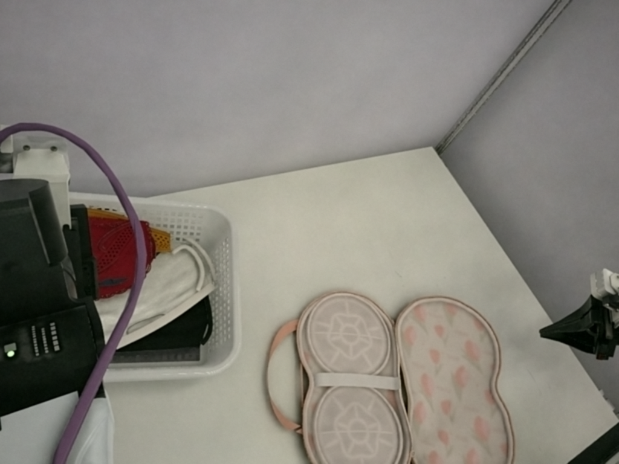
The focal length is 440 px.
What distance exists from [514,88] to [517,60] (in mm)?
61

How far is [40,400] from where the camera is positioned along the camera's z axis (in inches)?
9.46

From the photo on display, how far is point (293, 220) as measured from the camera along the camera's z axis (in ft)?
2.813

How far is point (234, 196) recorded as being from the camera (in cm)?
84.5

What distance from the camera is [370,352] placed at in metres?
0.747

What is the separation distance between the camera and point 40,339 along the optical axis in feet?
0.851

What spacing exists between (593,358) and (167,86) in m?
0.955

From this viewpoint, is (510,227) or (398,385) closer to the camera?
(398,385)

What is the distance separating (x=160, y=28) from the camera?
0.521m

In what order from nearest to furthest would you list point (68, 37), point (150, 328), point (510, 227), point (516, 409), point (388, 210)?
point (68, 37)
point (150, 328)
point (516, 409)
point (388, 210)
point (510, 227)

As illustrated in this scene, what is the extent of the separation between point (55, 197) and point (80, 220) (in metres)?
0.049

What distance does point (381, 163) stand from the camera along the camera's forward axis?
101.6 cm

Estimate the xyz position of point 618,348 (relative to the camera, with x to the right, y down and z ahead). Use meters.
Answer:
(0.604, 0.228, 0.864)

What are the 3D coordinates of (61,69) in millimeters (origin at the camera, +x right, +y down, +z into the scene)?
(-286, -188, 512)

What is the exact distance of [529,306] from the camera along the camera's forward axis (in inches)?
36.46

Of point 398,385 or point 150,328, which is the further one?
point 398,385

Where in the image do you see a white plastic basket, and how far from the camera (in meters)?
(217, 226), 0.709 meters

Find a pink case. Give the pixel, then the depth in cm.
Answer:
(372, 412), 69.3 cm

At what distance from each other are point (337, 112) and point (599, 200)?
52.2cm
